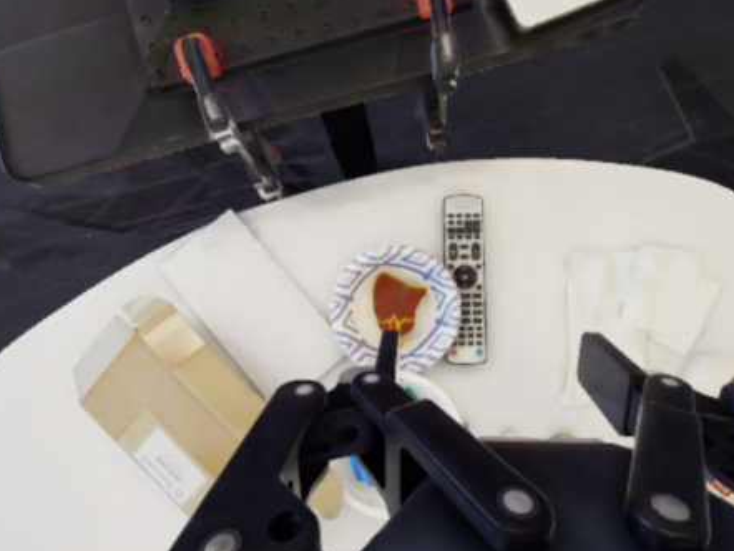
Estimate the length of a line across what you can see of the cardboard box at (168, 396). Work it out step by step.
Real size: about 15.3 cm
Edges: (117, 446), (214, 352)
Apparent size = sqrt((214 - 117)^2 + (446 - 352)^2) = 135 px
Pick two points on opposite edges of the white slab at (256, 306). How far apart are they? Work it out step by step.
Real size: about 11.5 cm
Edges: (217, 339), (290, 279)
Apparent size = sqrt((290 - 217)^2 + (339 - 279)^2) = 94 px
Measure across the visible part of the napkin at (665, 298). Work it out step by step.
Real size: about 11.8 cm
Edges: (650, 336), (686, 250)
Apparent size = sqrt((686 - 650)^2 + (336 - 250)^2) = 93 px
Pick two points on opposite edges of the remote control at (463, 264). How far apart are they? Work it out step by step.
Real size: about 20.6 cm
Edges: (462, 194), (466, 364)
Apparent size = sqrt((466 - 462)^2 + (364 - 194)^2) = 170 px
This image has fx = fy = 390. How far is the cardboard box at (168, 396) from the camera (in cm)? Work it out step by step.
Distance = focal length * real size / apparent size = 390 * 15.3 / 135 = 44.2 cm
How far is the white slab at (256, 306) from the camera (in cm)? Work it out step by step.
Distance = focal length * real size / apparent size = 390 * 11.5 / 94 = 47.7 cm
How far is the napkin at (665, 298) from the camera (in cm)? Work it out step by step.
Distance = focal length * real size / apparent size = 390 * 11.8 / 93 = 49.5 cm
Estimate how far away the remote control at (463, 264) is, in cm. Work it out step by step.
Distance = focal length * real size / apparent size = 390 * 20.6 / 170 = 47.3 cm
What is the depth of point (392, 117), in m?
1.27
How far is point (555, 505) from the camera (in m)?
0.07
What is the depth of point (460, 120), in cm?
127.0
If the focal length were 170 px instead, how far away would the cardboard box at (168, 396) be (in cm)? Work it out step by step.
Distance = focal length * real size / apparent size = 170 * 15.3 / 135 = 19.3 cm
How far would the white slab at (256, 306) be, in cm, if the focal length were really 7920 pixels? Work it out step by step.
Distance = focal length * real size / apparent size = 7920 * 11.5 / 94 = 968.9 cm
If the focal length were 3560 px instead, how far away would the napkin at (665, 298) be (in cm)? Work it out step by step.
Distance = focal length * real size / apparent size = 3560 * 11.8 / 93 = 451.7 cm
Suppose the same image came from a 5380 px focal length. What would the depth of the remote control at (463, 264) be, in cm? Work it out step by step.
Distance = focal length * real size / apparent size = 5380 * 20.6 / 170 = 651.9 cm
